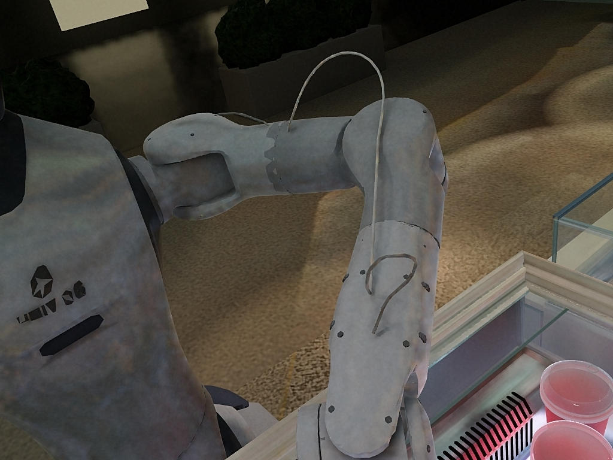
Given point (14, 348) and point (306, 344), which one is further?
point (306, 344)

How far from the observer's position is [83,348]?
0.597m

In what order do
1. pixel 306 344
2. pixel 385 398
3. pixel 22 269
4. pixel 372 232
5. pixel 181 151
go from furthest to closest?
pixel 306 344
pixel 181 151
pixel 22 269
pixel 372 232
pixel 385 398

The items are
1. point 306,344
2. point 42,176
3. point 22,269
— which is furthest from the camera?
point 306,344

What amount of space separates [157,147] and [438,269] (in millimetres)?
1765

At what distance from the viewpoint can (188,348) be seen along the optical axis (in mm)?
2122

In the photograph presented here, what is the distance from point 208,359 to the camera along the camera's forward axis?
204.7cm

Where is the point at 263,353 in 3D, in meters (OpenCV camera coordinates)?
(-0.161, 0.466, 2.013)

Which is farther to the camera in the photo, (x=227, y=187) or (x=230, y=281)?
(x=230, y=281)

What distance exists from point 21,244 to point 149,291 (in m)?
0.153

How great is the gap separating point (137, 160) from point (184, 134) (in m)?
0.068

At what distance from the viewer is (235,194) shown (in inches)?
27.52

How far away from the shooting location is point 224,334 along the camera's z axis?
215.6 centimetres

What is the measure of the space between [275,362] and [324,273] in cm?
55.7

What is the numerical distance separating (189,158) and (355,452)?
1.386 feet

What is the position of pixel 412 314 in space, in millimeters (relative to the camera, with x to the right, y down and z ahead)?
(86, 69, 434)

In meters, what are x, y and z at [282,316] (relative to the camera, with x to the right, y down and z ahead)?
(-0.097, 0.354, 2.183)

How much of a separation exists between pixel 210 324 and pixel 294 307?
1.182 feet

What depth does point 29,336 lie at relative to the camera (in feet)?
1.768

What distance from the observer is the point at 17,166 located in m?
0.569

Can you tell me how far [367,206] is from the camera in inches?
21.08

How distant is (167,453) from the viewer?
28.57 inches

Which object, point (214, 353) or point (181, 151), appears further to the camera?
point (214, 353)
